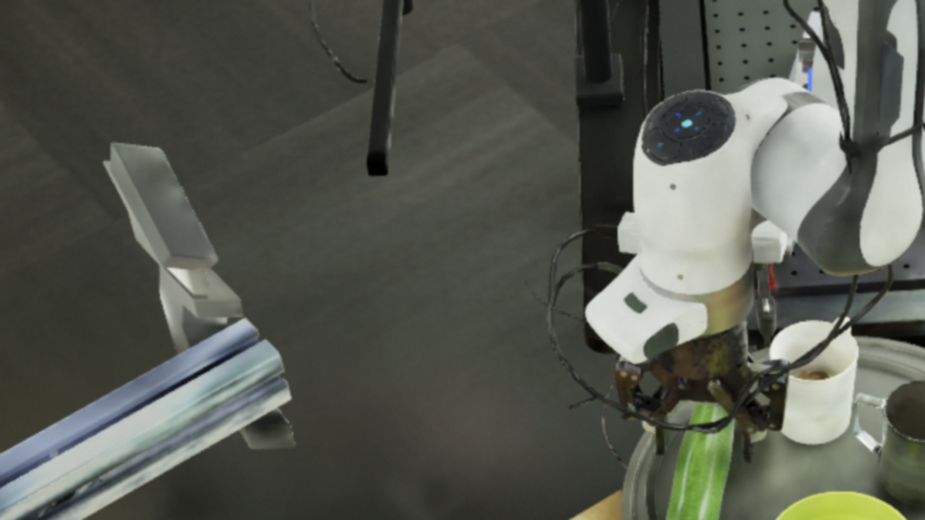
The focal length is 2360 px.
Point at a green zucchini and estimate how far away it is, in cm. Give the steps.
Position in the image: (691, 507)
Opposite edges: (672, 483), (722, 493)
Size in the image = √((722 - 672)² + (493 - 483)²) = 51 px
Actual size ≈ 4.2 cm
Distance from the camera = focal length · actual size / size in the image = 2360 · 4.2 / 51 = 194.4 cm
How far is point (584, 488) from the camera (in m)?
3.029
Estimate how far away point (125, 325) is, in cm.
328.7
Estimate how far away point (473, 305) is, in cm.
325.9
